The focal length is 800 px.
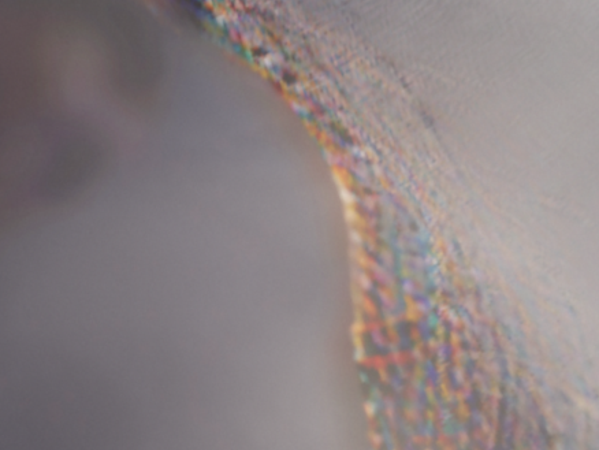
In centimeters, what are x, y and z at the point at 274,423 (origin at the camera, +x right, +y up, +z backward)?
(-0.9, -6.8, -27.5)

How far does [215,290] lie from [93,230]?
0.166 ft

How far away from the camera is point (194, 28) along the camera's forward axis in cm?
29.4

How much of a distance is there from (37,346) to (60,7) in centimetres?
12.1

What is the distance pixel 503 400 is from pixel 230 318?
0.321 ft

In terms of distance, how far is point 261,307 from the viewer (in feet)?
0.948

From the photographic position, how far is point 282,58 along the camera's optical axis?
295 millimetres

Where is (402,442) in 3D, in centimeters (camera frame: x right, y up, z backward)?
(3.4, -7.1, -26.3)

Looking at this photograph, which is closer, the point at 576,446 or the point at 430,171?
the point at 576,446

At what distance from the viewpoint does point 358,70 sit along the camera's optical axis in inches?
11.44

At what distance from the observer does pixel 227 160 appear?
0.992ft

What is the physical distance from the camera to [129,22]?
0.955 ft

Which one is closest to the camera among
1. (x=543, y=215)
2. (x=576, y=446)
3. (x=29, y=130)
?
(x=576, y=446)

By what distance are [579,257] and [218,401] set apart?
13.1cm

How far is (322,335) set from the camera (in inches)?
11.14

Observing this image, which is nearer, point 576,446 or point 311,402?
point 576,446

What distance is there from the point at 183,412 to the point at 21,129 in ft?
0.387

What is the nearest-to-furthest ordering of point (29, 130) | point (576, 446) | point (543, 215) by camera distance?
point (576, 446) → point (543, 215) → point (29, 130)

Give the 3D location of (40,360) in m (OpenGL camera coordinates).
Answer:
(-0.090, -0.047, -0.277)

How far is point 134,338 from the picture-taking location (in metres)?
0.285

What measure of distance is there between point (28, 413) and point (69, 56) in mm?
127

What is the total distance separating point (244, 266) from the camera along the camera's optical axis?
0.965 ft
